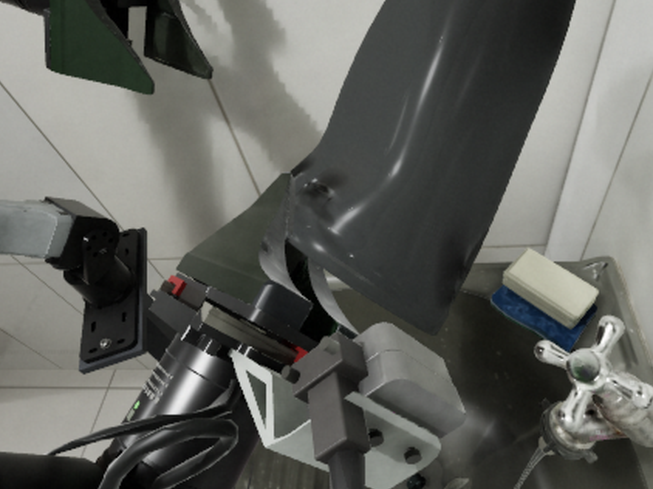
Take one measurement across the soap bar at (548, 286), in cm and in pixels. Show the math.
True size ≈ 5.5 cm
Edges: (536, 306), (562, 267)
Apparent size = √((562 - 536)² + (306 - 267)²) = 47 px
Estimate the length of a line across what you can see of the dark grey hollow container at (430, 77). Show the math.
True size ≈ 11.0 cm
Edges: (360, 43), (530, 127)
Apparent size = √((530 - 360)² + (127 - 43)²) = 190 px
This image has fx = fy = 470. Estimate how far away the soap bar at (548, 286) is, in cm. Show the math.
Depth = focal length · true size / apparent size = 470 · 5.5 / 47 = 55.0 cm
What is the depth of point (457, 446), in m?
0.634
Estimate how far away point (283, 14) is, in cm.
58.4
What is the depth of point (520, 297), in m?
0.560
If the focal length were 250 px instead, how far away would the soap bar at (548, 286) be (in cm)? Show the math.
Depth = focal length · true size / apparent size = 250 · 5.5 / 47 = 29.3 cm
